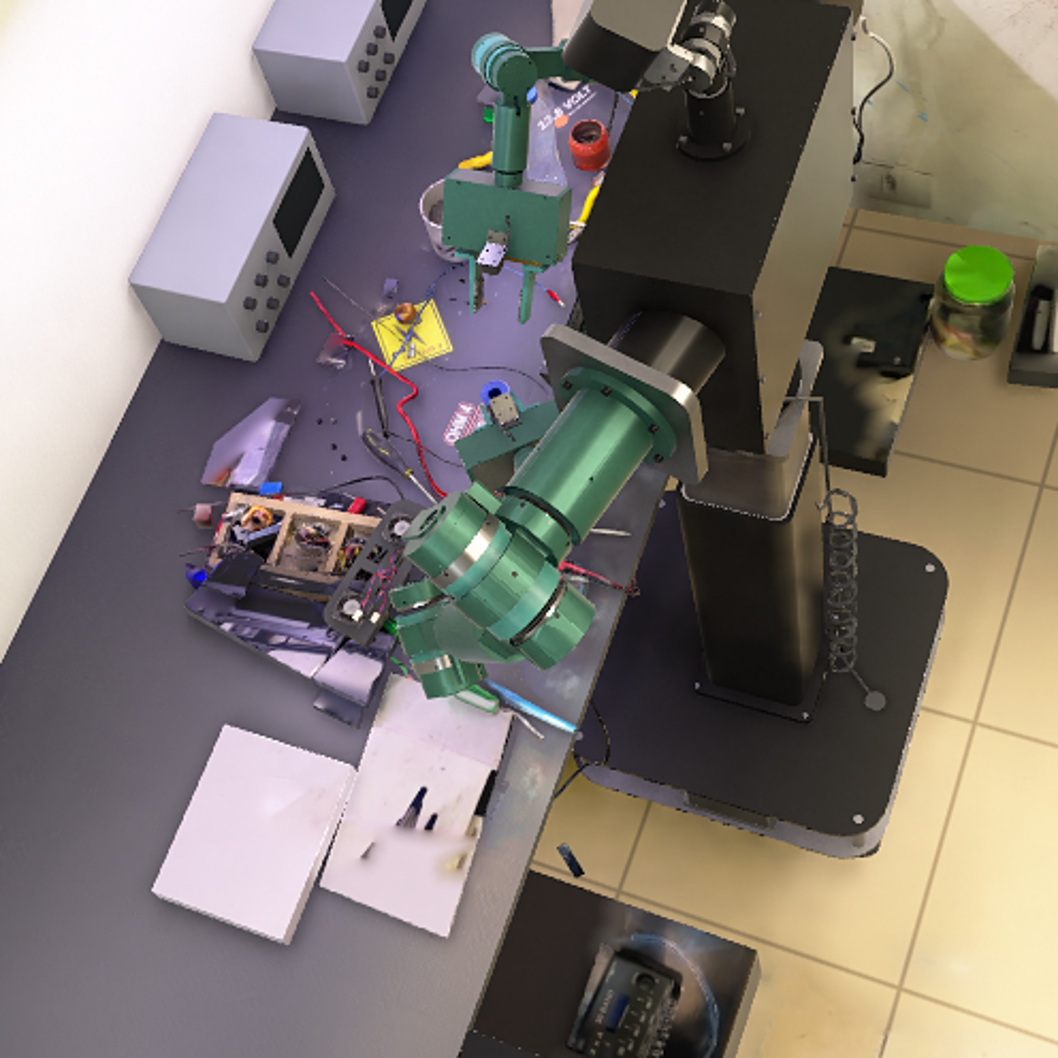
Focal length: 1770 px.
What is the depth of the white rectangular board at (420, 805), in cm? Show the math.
True span ≈ 17.1 cm
Endpoints: (354, 783), (481, 826)
Apparent span = √((481 − 354)² + (826 − 783)²) = 134 px
Depth = focal length × true span / apparent span = 1770 × 17.1 / 134 = 225.9 cm
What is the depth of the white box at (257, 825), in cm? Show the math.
True span ≈ 23.2 cm
Endpoints: (219, 919), (290, 745)
Apparent span = √((290 − 219)² + (919 − 745)²) = 188 px
Depth = focal length × true span / apparent span = 1770 × 23.2 / 188 = 218.4 cm
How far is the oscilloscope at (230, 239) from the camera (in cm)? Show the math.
True span ≈ 35.5 cm
Endpoints: (181, 345), (285, 123)
Apparent span = √((285 − 181)² + (345 − 123)²) = 245 px
Depth = focal length × true span / apparent span = 1770 × 35.5 / 245 = 256.5 cm
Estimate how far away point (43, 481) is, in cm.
244.0
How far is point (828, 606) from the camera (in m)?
2.62
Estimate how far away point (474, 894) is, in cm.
212.4
